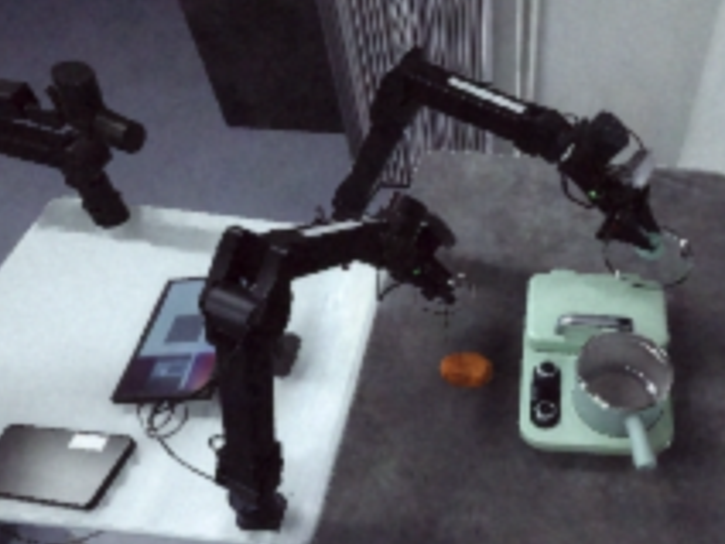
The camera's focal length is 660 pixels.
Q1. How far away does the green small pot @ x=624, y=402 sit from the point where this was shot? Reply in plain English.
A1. The green small pot @ x=624, y=402 sits 103.4 cm from the camera.

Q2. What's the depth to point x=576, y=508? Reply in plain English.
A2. The photo places point x=576, y=508 at a depth of 97.7 cm.

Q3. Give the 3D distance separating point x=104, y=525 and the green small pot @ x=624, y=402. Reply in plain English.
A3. The distance separating point x=104, y=525 and the green small pot @ x=624, y=402 is roughly 83.2 cm.

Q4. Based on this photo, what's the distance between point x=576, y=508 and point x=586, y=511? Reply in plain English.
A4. Measured point to point, point x=576, y=508 and point x=586, y=511 are 1.7 cm apart.

